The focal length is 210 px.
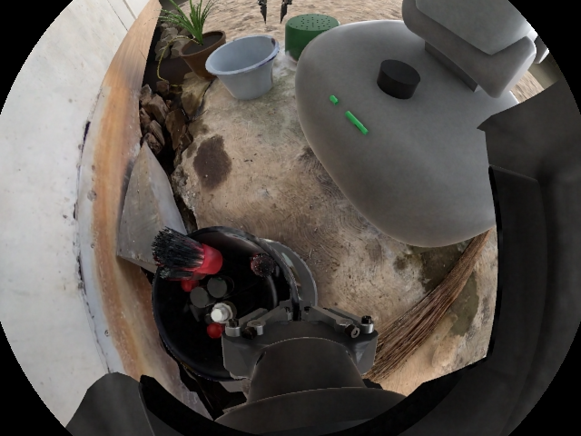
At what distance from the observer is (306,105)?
1.102ft

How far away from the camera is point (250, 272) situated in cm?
30.5

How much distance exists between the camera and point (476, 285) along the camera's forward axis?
0.390 m

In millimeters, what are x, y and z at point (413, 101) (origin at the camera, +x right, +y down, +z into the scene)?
(175, -166, 235)

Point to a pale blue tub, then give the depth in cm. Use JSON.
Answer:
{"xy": [244, 59], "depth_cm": 58.0}

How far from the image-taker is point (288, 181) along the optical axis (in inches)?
20.14

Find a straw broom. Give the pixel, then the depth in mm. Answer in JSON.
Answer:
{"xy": [446, 289], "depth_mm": 370}

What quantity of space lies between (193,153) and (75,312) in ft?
1.696

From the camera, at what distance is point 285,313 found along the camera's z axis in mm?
144

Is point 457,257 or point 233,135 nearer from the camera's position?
point 457,257

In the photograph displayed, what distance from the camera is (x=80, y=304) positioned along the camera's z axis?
18.4 centimetres

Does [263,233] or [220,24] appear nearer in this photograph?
[263,233]

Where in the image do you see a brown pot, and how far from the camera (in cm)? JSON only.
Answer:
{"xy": [192, 52], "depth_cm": 54.9}

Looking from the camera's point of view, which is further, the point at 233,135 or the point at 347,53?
the point at 233,135

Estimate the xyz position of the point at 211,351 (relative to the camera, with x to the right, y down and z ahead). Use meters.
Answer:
(-0.097, 0.165, 0.215)

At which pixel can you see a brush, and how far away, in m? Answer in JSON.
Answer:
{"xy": [191, 251], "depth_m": 0.185}

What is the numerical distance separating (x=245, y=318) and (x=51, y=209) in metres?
0.359

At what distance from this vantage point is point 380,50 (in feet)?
0.878

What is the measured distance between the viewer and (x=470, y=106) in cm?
22.3

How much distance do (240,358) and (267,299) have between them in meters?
0.271

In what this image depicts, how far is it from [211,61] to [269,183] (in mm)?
440
